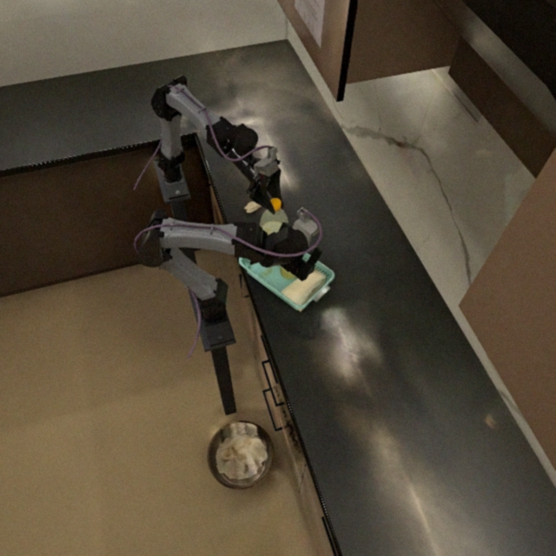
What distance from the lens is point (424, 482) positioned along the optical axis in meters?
1.259

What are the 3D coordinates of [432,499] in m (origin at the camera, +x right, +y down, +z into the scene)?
(0.388, 0.556, 1.237)

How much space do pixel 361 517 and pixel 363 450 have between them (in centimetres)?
16.2

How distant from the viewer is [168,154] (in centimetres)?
168.1

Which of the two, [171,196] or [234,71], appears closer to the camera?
[171,196]

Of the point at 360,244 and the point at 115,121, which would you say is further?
the point at 115,121

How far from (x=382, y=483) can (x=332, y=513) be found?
0.151 metres

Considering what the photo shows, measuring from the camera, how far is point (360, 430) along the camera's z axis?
4.370 ft

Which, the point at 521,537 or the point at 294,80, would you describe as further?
the point at 294,80

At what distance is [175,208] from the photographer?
1950mm

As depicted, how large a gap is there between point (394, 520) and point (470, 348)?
1.802ft

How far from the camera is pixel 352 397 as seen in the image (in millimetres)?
1384

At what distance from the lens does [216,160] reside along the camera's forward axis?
1.917m

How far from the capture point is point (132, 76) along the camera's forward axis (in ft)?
7.278

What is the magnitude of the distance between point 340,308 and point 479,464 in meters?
0.572

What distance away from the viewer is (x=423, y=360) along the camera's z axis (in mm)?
1449

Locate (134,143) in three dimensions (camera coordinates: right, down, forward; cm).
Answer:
(-57.4, -53.6, 196.5)
